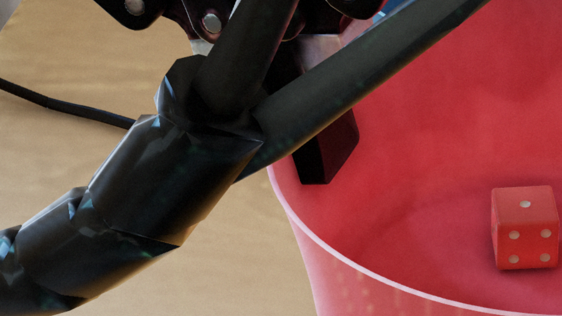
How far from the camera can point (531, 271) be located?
0.338m

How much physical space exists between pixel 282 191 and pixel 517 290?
0.064 metres

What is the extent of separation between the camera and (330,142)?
1.066ft

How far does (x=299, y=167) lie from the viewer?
32.4 cm

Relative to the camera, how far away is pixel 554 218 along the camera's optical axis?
329 millimetres

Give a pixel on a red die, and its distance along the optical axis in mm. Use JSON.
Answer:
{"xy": [518, 218], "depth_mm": 330}

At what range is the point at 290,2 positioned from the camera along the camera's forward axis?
12.4 centimetres

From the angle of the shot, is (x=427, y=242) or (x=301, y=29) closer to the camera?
(x=301, y=29)

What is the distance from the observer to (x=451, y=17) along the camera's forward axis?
4.80 inches

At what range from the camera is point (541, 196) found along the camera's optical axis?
0.336 metres

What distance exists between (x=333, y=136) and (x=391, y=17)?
0.662 ft

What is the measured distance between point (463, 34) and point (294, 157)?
61mm

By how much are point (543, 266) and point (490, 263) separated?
1.3cm

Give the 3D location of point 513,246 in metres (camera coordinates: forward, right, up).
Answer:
(0.333, 0.054, -0.021)

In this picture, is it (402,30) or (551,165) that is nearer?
(402,30)

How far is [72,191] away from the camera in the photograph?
0.148 m

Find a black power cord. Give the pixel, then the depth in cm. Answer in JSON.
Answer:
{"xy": [84, 109], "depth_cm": 56.4}

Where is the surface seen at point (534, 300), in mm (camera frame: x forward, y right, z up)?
(329, 59, -33)
